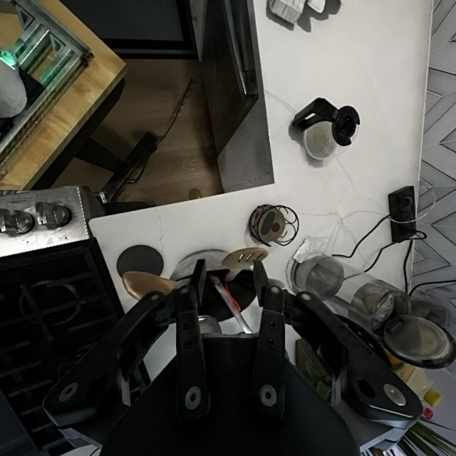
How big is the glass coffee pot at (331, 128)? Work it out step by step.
Actual size ≈ 15.8 cm
Edge pixels: (309, 104), (346, 150)
Apparent size = √((346 − 309)² + (150 − 104)²) = 59 px
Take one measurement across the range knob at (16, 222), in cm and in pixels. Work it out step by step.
Actual size ≈ 5.1 cm
Edge pixels: (16, 210), (16, 234)
Apparent size = 234 − 210 = 24 px
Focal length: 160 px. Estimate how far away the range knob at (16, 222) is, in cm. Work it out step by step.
Distance from the camera = focal length × actual size / apparent size = 160 × 5.1 / 24 = 34.0 cm
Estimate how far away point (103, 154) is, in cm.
73.5
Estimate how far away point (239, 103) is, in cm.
63.6
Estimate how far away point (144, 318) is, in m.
0.090
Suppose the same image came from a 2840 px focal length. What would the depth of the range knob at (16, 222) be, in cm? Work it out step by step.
Distance from the camera = focal length × actual size / apparent size = 2840 × 5.1 / 24 = 603.5 cm
